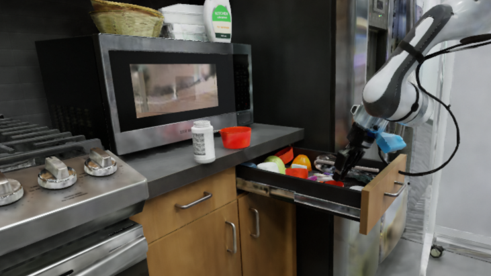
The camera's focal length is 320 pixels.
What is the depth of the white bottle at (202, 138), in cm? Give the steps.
Actual size ~ 10.9 cm
Edge pixels: (201, 120), (205, 163)
Size in the image = sqrt((205 - 201)**2 + (163 - 120)**2) = 43 px
Distance from the camera = focal length * actual size / size in the image = 320 * 10.9 / 43 = 81.1 cm
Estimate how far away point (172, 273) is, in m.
0.809
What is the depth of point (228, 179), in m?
0.933
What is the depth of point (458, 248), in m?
1.911
